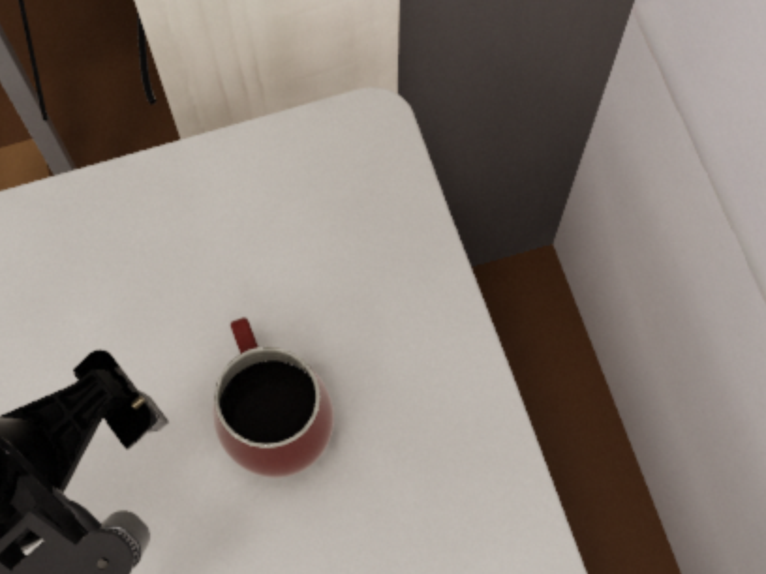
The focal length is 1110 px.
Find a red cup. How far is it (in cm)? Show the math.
Location: (254, 430)
Edges: (258, 474), (288, 351)
Size in pixels = √((288 - 258)² + (474 - 351)²) = 127 px
Real size ≈ 9.7 cm
Distance from the camera = focal length × real size / size in pixels = 1110 × 9.7 / 127 = 84.8 cm
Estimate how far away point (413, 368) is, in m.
0.884
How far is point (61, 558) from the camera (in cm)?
53.7
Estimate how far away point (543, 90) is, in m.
1.268
